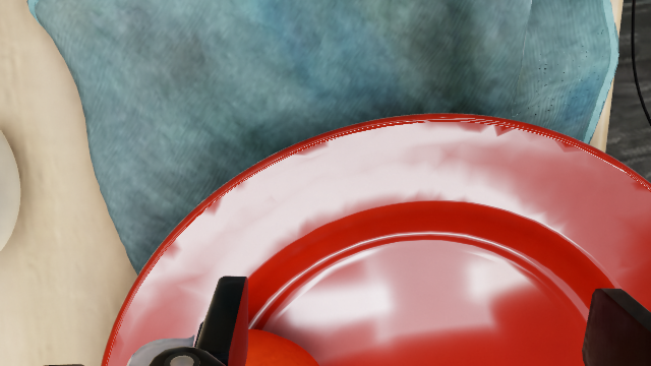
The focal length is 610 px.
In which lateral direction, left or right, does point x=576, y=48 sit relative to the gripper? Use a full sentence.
The side of the gripper that point x=576, y=48 is on is the right.
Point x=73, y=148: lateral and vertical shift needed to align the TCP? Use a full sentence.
Pointing the fingers straight at point x=73, y=148 calls for a shift of 11.7 cm to the left and 2.3 cm up.
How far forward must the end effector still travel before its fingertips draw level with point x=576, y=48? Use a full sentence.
The approach depth from the fingertips to point x=576, y=48 is about 8.7 cm.
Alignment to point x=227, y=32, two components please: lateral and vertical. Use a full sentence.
The sideways and vertical offset from the gripper's axis to point x=227, y=32 is 5.6 cm to the left and 6.6 cm up.
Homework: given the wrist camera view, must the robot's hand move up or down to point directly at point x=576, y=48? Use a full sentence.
Judging by the wrist camera, the tool tip reaches alignment with point x=576, y=48 by moving up.
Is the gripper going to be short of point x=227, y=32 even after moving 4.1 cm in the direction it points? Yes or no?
Yes
